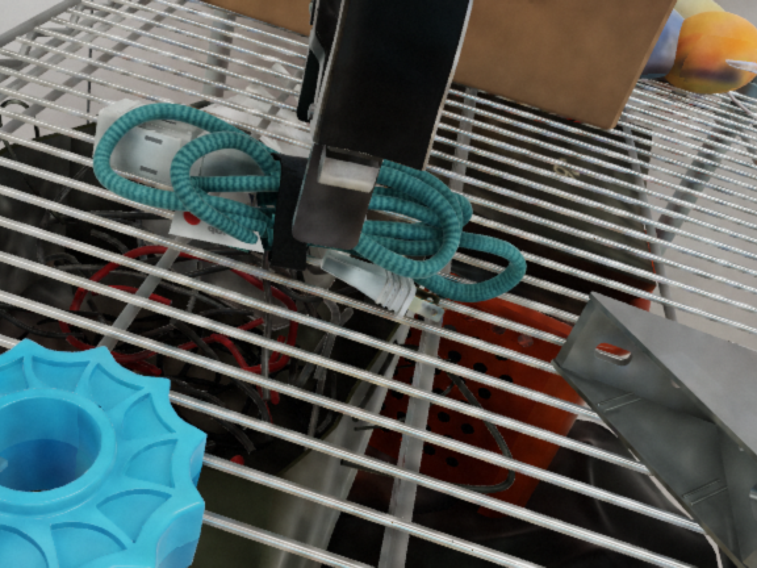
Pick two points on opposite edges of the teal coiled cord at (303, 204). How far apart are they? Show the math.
Actual size ≈ 18.4 cm
Opposite edges: (96, 128), (517, 282)
Apparent size = √((517 − 96)² + (282 − 128)²) = 448 px
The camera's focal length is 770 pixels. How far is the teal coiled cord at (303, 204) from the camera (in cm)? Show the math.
Depth = focal length × actual size / apparent size = 770 × 18.4 / 448 = 31.6 cm
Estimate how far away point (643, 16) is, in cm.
48.2
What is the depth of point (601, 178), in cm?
47.6
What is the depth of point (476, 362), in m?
0.604
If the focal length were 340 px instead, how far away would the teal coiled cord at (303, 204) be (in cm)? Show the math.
Depth = focal length × actual size / apparent size = 340 × 18.4 / 448 = 14.0 cm
